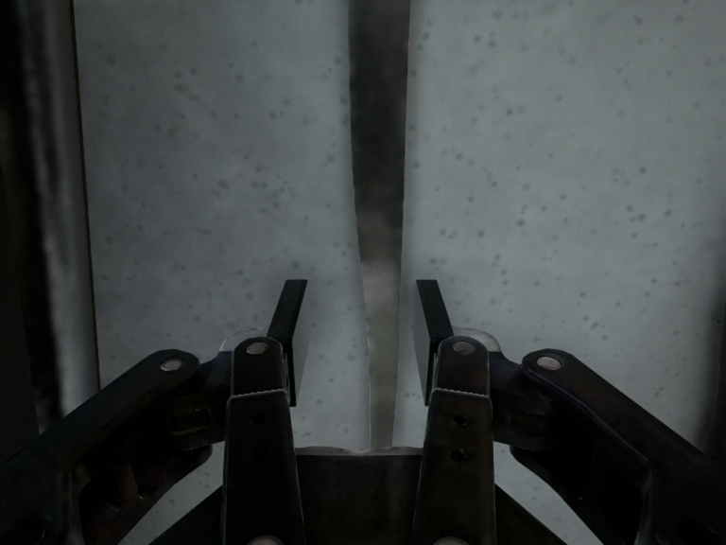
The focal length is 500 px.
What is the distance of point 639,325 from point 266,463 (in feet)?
0.520

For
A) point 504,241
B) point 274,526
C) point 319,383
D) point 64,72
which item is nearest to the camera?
point 274,526

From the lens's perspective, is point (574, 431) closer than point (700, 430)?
Yes

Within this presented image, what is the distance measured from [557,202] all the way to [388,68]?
0.232ft

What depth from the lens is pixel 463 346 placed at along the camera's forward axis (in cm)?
12.0

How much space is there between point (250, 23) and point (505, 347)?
14.0 cm

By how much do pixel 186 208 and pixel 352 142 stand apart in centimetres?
6.0

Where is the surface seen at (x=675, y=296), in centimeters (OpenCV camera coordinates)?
(11.3, 0.9, 18.2)

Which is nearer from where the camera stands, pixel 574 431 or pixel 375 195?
pixel 574 431

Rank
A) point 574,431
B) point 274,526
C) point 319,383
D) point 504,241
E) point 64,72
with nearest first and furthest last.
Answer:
point 274,526 < point 574,431 < point 64,72 < point 504,241 < point 319,383

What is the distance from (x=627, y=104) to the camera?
0.507 feet

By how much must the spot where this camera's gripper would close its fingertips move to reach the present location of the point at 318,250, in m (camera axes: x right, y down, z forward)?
(-0.015, -0.019, 0.009)

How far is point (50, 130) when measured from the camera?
5.73 inches

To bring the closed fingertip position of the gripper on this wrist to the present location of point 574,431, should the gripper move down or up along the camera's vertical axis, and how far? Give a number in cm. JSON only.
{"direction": "down", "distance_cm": 2.7}

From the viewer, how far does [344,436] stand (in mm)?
209

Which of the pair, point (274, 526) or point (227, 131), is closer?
point (274, 526)

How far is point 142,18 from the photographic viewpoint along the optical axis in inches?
5.73

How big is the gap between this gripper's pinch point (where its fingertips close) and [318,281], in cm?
2.2

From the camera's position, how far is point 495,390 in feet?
0.377

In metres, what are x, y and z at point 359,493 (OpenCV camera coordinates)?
(-0.001, 0.037, 0.085)

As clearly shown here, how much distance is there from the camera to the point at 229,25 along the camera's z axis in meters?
0.146

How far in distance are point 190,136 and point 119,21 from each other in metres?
0.036

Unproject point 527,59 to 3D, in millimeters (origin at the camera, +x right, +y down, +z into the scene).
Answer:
(49, -63, 149)

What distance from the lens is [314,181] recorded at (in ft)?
0.541

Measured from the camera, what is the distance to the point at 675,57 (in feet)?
0.489

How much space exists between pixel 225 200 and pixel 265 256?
0.024 meters

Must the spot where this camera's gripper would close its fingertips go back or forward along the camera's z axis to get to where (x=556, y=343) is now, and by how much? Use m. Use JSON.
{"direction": "forward", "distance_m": 0.024}
